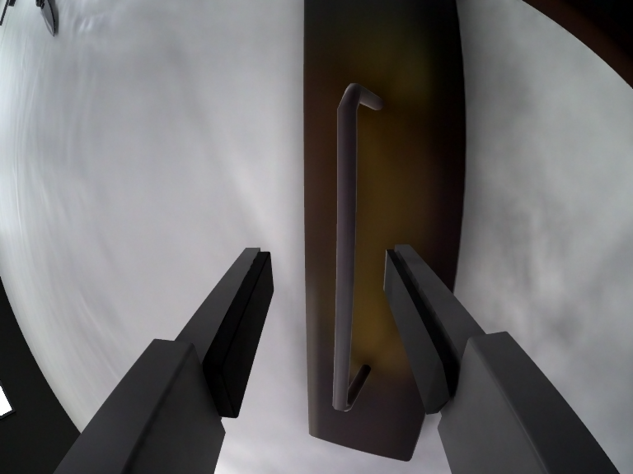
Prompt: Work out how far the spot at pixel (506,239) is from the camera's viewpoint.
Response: approx. 0.102 m

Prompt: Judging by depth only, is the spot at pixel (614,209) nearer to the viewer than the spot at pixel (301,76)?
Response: yes

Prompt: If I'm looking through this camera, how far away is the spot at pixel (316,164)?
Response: approx. 0.106 m

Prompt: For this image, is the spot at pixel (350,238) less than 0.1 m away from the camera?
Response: yes

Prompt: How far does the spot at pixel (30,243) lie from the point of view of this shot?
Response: approx. 0.402 m

